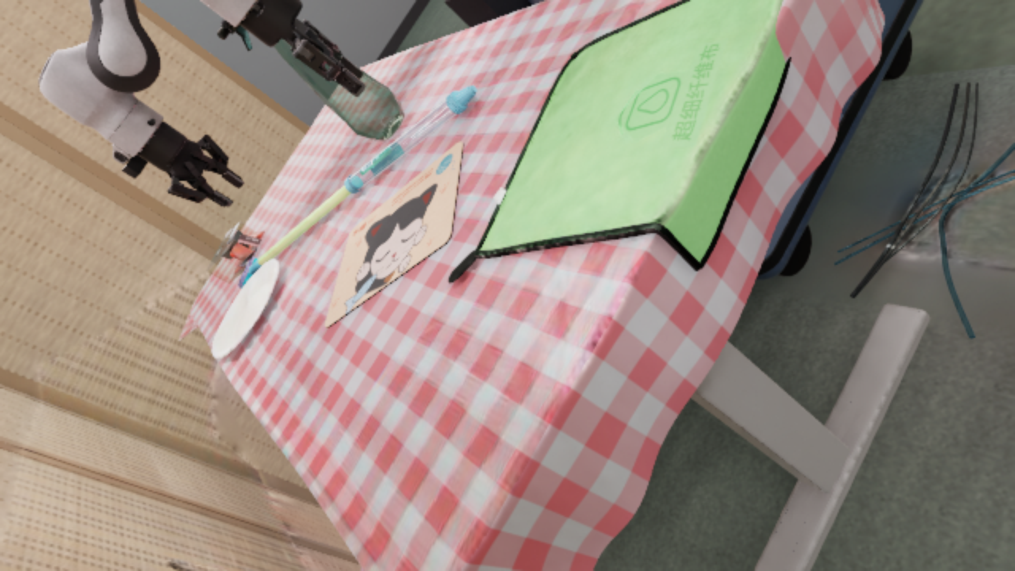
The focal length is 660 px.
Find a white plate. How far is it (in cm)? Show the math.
Pixel: (241, 322)
Opposite edges: (217, 358), (276, 260)
Size in pixels = √((276 − 217)² + (358 − 260)²) = 114 px
Physical size ≈ 19.9 cm
Depth = focal length × physical size ÷ size in pixels = 660 × 19.9 ÷ 114 = 115.2 cm
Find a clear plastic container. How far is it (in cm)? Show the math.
Pixel: (241, 260)
Opposite edges: (222, 280), (254, 231)
Size in pixels = √((254 − 222)² + (280 − 231)²) = 59 px
Physical size ≈ 12.6 cm
Depth = focal length × physical size ÷ size in pixels = 660 × 12.6 ÷ 59 = 140.9 cm
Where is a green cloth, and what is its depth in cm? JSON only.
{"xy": [652, 130], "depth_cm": 58.8}
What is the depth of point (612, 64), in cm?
70.6
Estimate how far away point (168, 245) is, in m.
1.734
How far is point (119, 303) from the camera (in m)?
1.673
